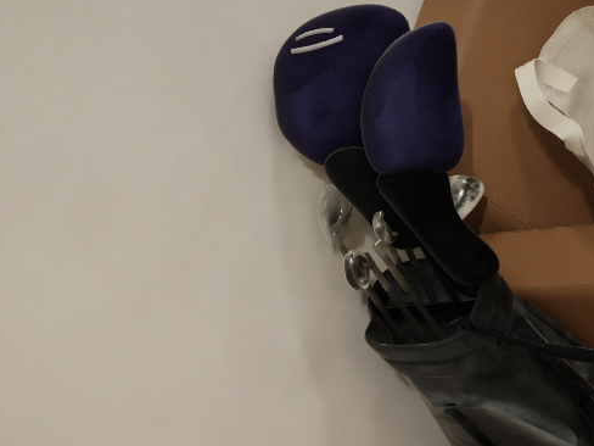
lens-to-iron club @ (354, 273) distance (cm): 83
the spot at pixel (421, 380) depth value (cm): 86
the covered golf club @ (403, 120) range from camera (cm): 71
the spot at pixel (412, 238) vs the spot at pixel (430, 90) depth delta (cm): 14
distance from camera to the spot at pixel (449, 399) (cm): 86
